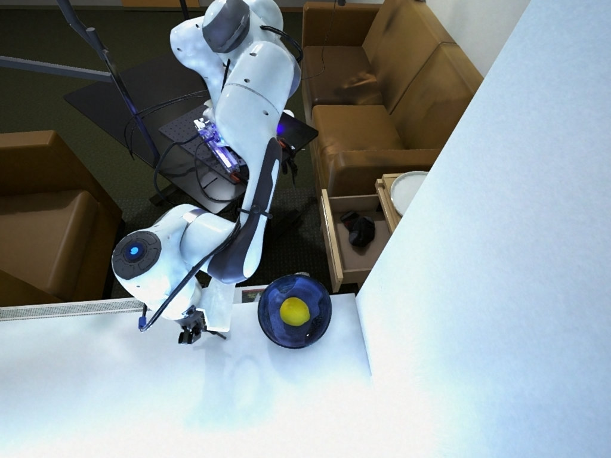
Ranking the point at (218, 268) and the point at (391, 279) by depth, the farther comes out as the point at (391, 279).
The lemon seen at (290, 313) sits 0.68 m from the camera.
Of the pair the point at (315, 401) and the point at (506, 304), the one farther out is the point at (315, 401).
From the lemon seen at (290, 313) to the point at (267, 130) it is 0.43 m.
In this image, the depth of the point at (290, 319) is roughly 0.68 m.
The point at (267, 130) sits 0.47 m from the camera.
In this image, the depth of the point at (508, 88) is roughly 0.23 m.
